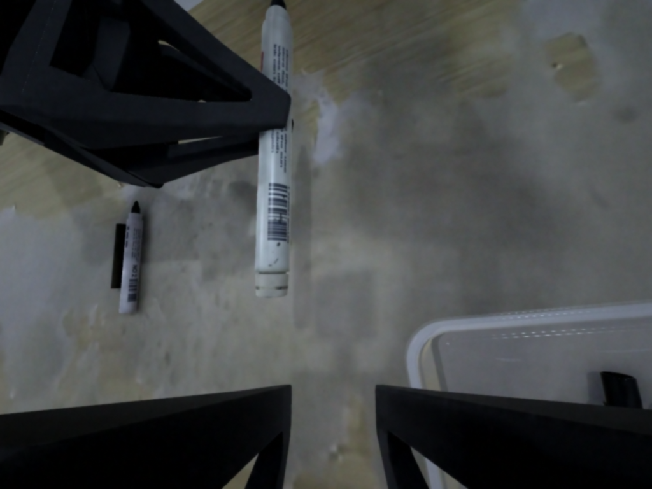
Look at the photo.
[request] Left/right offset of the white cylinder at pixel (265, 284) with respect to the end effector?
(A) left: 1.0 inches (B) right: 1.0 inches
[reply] (A)
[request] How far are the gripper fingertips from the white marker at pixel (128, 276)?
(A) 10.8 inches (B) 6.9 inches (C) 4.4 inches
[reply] (A)
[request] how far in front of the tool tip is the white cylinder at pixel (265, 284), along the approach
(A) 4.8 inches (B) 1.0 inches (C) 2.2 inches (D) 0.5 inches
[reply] (D)
